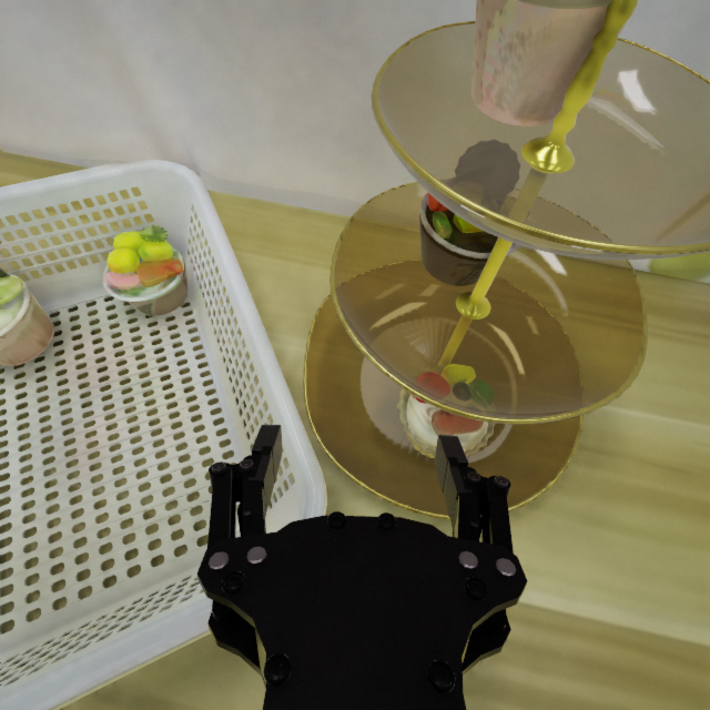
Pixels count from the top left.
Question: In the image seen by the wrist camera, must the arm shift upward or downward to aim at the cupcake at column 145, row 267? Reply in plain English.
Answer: The gripper should go up.

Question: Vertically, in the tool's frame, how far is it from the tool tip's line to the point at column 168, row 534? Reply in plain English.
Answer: 12 cm down in the wrist view.

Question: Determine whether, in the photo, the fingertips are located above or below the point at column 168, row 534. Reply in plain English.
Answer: In the photo, the fingertips are above the point at column 168, row 534.

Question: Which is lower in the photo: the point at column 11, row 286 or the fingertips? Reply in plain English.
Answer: The fingertips are lower in the photo.

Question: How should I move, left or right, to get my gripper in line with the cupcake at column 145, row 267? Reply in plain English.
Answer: Left, that's it.

